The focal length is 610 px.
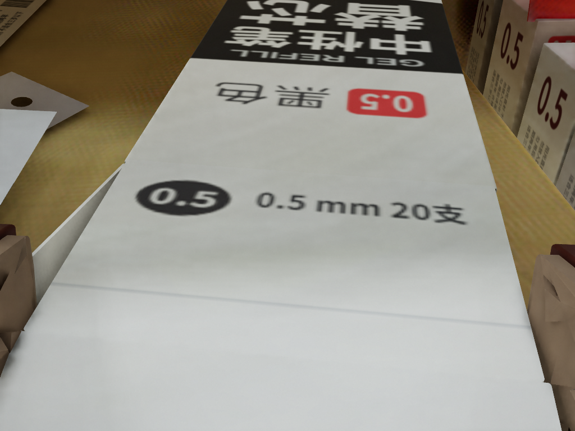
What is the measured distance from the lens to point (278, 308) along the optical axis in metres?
0.065

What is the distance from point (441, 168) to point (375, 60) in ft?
0.136

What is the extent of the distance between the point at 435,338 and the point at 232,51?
8.3 centimetres

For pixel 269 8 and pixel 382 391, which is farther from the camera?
pixel 269 8

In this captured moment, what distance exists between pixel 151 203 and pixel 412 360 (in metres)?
0.040

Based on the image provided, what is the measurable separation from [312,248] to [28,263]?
3.2 cm

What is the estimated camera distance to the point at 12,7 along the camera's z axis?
278mm

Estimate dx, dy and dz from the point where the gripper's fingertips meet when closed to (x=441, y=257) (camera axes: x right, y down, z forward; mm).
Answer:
(19, -8, 5)

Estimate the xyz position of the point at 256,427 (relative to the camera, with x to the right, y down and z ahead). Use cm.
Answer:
(-0.3, 1.9, 5.4)

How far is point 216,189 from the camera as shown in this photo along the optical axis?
0.084 metres

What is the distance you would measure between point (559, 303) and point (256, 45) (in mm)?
90

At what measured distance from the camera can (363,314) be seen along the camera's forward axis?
0.211ft

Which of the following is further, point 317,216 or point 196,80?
point 196,80

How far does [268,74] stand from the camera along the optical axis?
11.6cm

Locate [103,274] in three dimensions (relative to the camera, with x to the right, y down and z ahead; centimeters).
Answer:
(-2.1, 0.7, 6.9)

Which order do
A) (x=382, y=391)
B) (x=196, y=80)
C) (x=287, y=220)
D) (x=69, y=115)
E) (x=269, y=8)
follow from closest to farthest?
(x=382, y=391)
(x=287, y=220)
(x=196, y=80)
(x=269, y=8)
(x=69, y=115)

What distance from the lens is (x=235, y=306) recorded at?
6.5 cm

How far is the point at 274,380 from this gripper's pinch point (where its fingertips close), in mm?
10

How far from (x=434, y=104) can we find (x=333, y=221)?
0.040 m

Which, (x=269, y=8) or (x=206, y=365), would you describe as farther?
(x=269, y=8)

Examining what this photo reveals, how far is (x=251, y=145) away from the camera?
94 mm

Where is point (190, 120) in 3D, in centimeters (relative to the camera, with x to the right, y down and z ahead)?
(-1.6, -1.6, 10.1)

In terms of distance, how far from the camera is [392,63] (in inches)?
4.80

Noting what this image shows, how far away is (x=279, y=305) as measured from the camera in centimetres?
6.5

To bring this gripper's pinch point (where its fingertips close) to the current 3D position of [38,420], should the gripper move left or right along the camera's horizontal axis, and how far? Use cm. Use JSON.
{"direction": "left", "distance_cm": 2.2}

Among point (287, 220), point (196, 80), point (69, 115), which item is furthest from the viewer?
point (69, 115)
